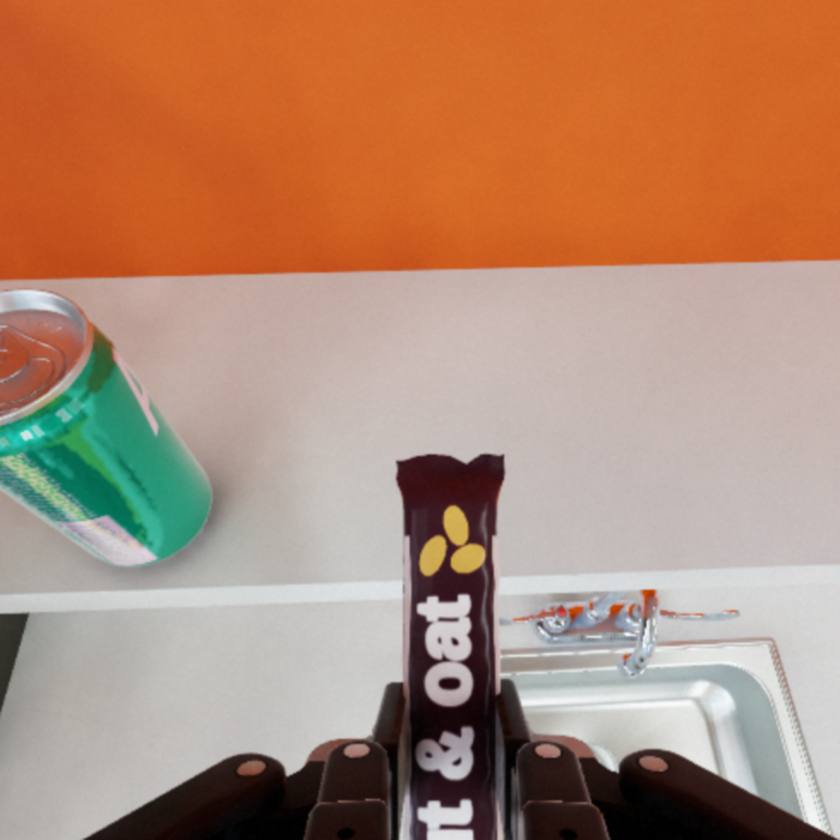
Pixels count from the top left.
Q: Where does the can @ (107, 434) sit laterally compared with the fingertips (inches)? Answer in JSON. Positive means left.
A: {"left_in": 4.2}
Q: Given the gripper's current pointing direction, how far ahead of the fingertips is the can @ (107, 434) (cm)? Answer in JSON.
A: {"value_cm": 2.6}
